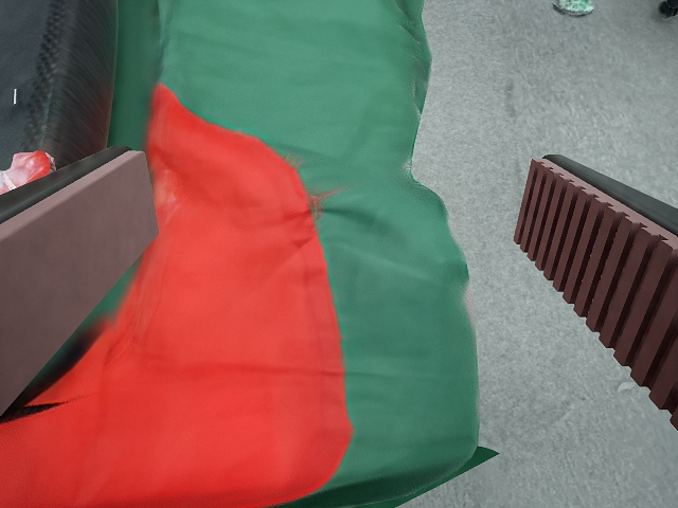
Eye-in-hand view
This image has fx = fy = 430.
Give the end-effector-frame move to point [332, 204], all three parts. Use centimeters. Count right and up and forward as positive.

(-0.2, -5.5, 12.6)

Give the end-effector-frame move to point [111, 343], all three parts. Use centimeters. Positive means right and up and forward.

(-13.5, -13.3, 10.1)

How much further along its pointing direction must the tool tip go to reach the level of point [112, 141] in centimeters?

20.8

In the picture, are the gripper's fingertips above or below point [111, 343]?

above

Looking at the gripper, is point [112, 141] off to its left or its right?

left

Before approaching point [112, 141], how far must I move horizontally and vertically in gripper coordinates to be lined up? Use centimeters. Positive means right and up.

(-16.0, -3.7)

